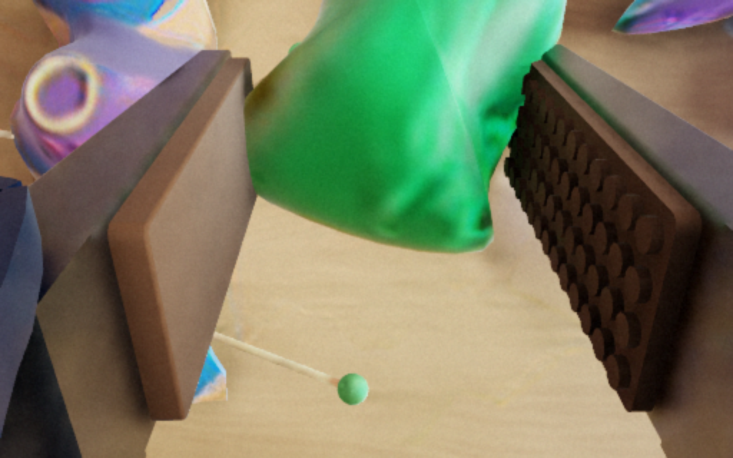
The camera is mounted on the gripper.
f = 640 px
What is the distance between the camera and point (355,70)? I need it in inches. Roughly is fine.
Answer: Depth: 3 inches.
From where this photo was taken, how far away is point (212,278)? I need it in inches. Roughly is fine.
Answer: 3 inches or so.
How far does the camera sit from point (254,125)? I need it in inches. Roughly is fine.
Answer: About 3 inches from the camera.
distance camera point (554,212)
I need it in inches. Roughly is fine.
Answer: Roughly 3 inches from the viewpoint.
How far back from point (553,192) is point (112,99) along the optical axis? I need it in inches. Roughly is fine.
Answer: By about 3 inches.
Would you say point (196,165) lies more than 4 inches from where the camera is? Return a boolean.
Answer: False
